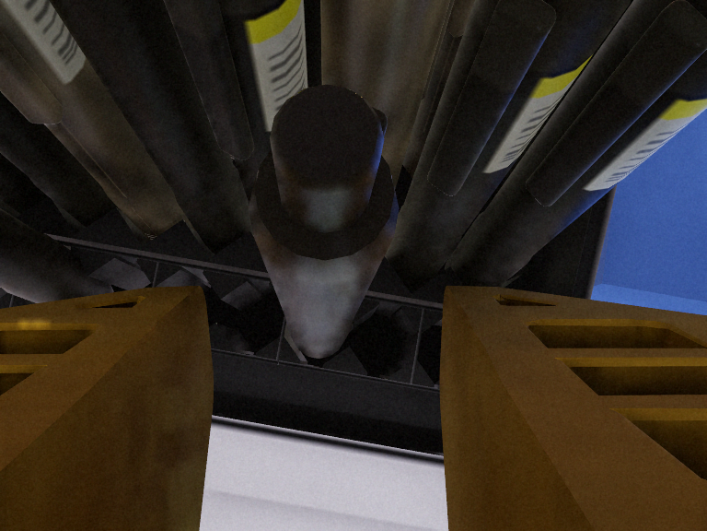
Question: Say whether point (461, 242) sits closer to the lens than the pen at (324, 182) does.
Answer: nope

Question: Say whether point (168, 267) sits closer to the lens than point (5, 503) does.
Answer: nope

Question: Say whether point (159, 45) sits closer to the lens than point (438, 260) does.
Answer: yep

